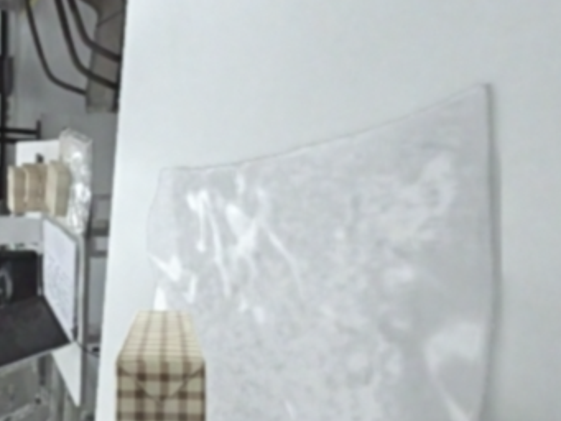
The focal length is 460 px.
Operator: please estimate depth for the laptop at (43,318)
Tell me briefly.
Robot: That's 41.1 inches.
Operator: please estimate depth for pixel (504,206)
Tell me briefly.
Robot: That's 5.5 inches.
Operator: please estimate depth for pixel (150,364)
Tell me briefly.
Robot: That's 5.9 inches.
